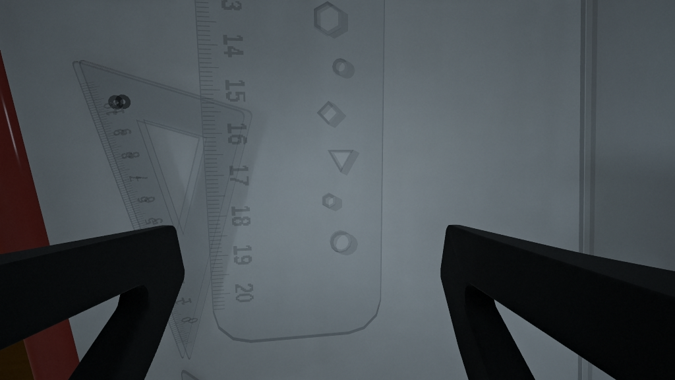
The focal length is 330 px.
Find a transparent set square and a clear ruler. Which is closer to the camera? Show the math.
Transparent set square: at (103, 142), depth ≈ 14.1 cm
Clear ruler: at (258, 182), depth ≈ 8.2 cm
Depths: 8.2 < 14.1
Closer to the camera: clear ruler
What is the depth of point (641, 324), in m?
0.029
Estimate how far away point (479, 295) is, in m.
0.065
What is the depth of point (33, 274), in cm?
4.1
